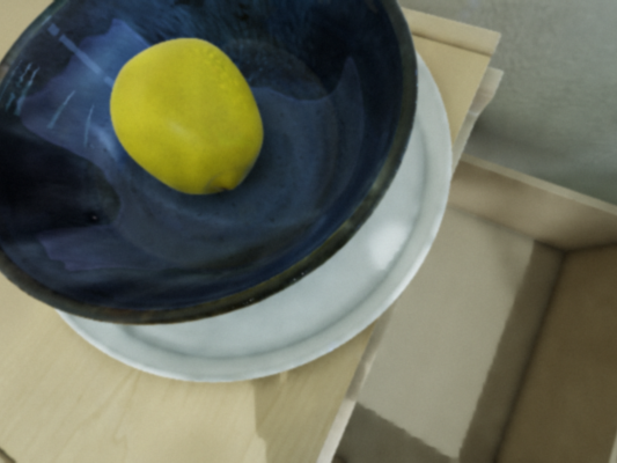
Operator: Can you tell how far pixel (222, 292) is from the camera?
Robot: 8.4 centimetres.
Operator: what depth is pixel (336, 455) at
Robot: 28.1 centimetres.
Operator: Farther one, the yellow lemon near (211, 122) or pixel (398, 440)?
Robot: Pixel (398, 440).
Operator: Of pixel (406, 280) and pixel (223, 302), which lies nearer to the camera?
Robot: Pixel (223, 302).
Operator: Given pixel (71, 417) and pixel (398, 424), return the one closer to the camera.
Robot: Pixel (71, 417).
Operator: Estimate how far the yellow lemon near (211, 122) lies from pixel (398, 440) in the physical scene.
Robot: 35.0 centimetres.
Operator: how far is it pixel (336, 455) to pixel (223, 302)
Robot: 30.9 centimetres.
